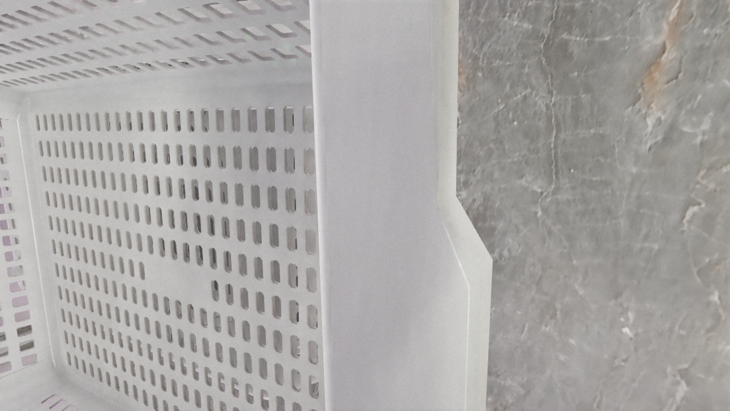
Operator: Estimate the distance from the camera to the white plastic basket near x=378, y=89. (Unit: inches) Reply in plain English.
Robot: I'd say 1.4 inches.
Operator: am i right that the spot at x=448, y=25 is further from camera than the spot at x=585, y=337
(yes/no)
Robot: no
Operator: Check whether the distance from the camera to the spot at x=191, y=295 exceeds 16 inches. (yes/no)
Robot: no
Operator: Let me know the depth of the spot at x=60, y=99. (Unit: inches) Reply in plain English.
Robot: Depth: 9.7 inches.
